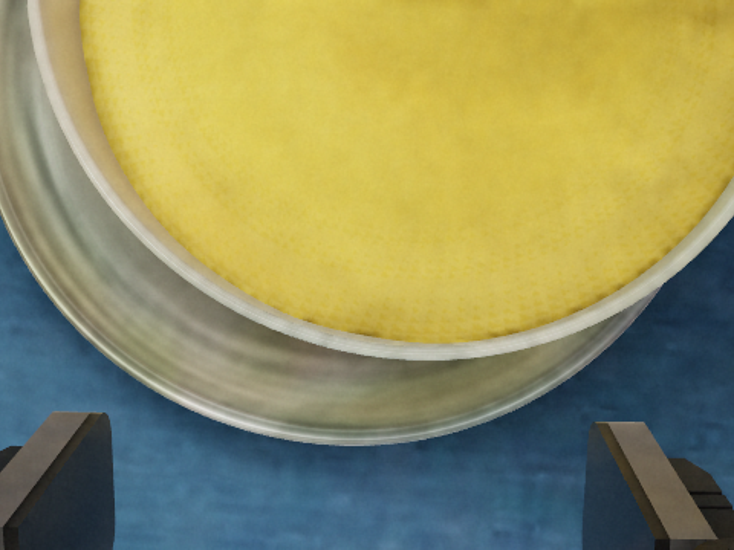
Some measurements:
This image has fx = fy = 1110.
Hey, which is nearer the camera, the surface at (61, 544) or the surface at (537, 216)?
the surface at (61, 544)

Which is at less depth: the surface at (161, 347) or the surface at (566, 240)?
the surface at (566, 240)

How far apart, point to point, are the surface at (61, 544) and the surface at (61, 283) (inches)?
3.3 in

